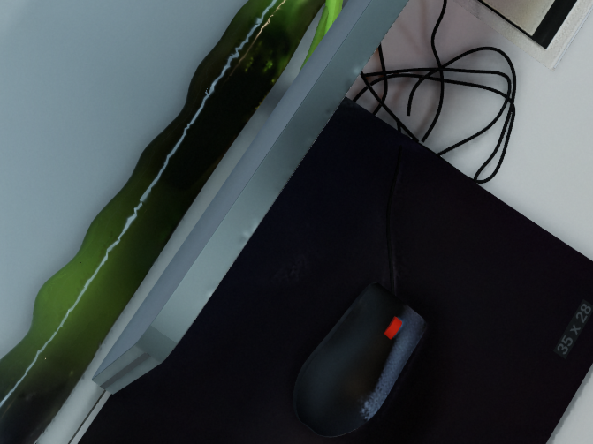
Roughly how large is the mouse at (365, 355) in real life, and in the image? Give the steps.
True size: about 11.5 cm
Edges: (308, 427), (406, 304)
Apparent size = sqrt((406 - 308)^2 + (427 - 304)^2) = 157 px
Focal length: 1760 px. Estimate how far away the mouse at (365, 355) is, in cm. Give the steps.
Depth = focal length * true size / apparent size = 1760 * 11.5 / 157 = 128.9 cm
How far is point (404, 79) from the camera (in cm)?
135.5
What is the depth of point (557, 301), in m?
1.330
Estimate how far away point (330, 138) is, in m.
1.308
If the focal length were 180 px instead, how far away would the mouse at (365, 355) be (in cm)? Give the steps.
Depth = focal length * true size / apparent size = 180 * 11.5 / 157 = 13.2 cm
